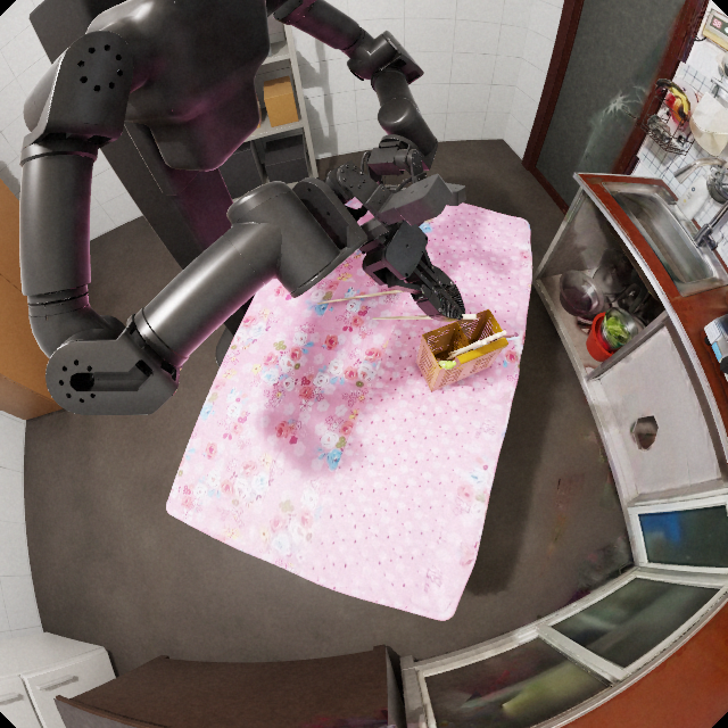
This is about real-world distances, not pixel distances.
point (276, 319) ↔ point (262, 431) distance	0.274 metres
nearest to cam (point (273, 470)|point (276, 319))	Point (273, 470)
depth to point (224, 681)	0.818 metres
